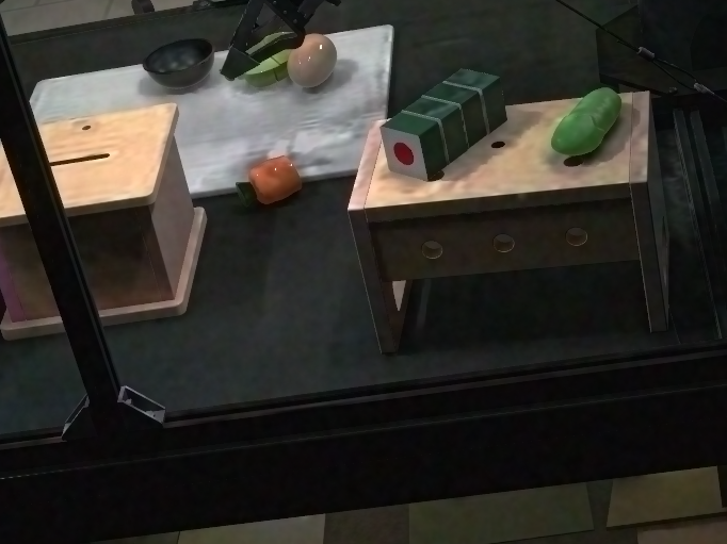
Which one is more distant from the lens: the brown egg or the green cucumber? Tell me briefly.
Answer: Looks like the brown egg.
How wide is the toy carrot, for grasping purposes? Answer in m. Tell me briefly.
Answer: Maybe 0.03 m.
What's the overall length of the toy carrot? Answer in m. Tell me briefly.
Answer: Best guess, 0.05 m.
